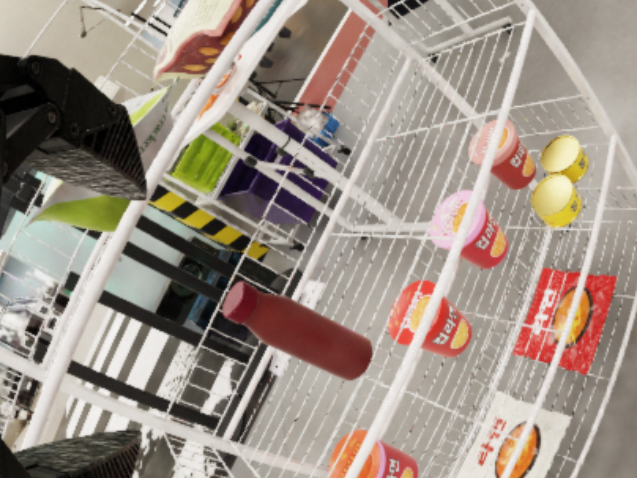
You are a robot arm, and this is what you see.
(1) Who is nearer to the camera, the yellow tin at [560, 149] or the white wire rack at [186, 112]?
Solution: the white wire rack
(2) Pixel [363, 139] — depth? Use meters.
Solution: 2.067 m
(3) How much distance separates the camera from pixel [634, 84]? Use meters.
Solution: 0.956 m
(4) The white wire rack at [186, 112] is how far from the yellow tin at [560, 149]? Use meters.
Solution: 0.612 m
(5) Is distance camera to pixel [467, 461] smaller than 0.32 m?
Solution: no
(6) How much deeper does pixel [604, 120] sit in the image than pixel [128, 433]? Use meters.
Solution: 0.429 m
